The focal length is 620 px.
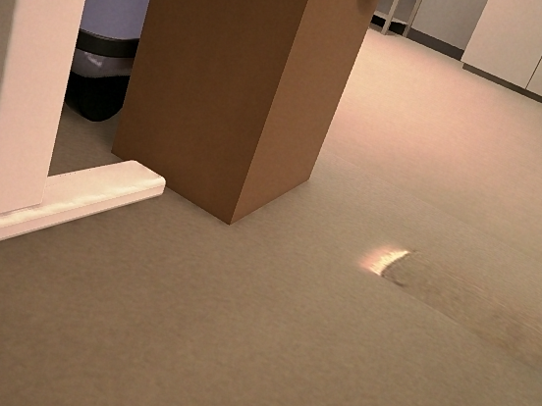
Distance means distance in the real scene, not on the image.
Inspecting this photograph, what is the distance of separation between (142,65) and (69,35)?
292 mm

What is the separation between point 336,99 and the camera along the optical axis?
3.619ft

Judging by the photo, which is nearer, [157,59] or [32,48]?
[32,48]

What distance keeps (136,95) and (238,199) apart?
228 mm

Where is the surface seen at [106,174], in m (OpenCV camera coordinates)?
(-0.223, -0.039, 0.864)

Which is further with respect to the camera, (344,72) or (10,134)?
(344,72)

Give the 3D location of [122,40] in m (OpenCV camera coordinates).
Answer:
(-0.222, -0.243, 0.947)

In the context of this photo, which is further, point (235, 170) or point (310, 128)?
point (310, 128)

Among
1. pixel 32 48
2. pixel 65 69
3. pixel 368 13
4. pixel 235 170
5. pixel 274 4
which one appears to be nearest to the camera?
pixel 32 48

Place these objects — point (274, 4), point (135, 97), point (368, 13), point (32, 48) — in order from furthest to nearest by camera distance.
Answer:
point (368, 13) → point (135, 97) → point (274, 4) → point (32, 48)

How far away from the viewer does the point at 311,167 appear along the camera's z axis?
116.8cm

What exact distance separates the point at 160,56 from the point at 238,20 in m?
0.143

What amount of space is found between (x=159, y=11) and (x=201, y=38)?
0.082 m

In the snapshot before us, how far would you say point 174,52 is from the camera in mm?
903

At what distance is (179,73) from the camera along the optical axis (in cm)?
90.5

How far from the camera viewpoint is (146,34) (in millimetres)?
922

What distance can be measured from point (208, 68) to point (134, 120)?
162 mm

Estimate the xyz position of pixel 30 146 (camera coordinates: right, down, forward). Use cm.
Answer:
(-25.4, -6.0, 67.8)

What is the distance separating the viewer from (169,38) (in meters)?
0.902

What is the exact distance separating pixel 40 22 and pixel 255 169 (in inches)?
14.64

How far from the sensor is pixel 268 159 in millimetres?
929

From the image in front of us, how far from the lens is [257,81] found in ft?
2.760

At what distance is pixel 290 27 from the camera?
801mm
